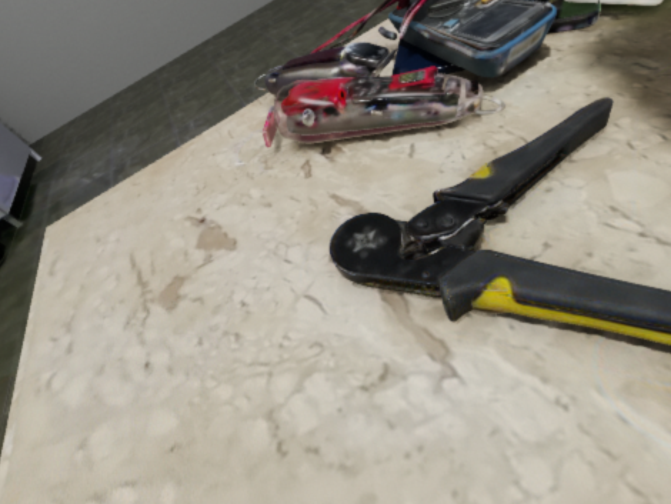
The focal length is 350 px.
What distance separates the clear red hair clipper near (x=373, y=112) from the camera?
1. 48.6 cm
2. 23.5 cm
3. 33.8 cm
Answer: 2
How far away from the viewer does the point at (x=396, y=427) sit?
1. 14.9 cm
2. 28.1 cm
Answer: 1
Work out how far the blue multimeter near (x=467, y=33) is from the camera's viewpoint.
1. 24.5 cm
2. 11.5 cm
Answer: 1
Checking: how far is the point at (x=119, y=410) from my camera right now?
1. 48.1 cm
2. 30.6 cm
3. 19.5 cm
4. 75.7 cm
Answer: 3
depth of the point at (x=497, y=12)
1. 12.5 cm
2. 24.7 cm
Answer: 2
